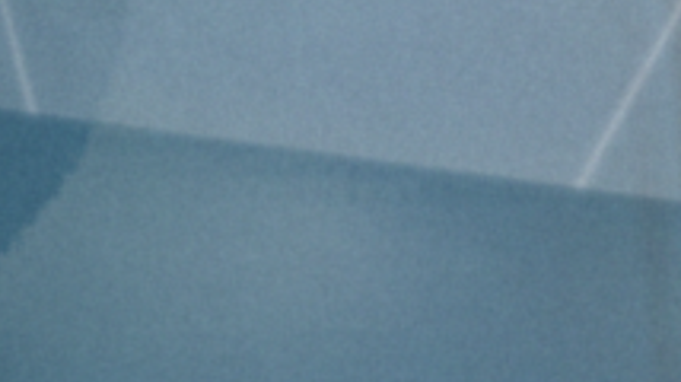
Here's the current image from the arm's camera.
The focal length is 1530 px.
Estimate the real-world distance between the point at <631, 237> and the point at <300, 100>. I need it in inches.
Approx. 1.1 inches

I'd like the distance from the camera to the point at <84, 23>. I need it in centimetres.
Approx. 12.1 centimetres

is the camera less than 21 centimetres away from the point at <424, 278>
Yep

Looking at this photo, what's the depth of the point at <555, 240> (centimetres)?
Approx. 11.7 centimetres

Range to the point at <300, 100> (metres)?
Approx. 0.120 metres

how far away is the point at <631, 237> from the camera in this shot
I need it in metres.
Approx. 0.117 metres

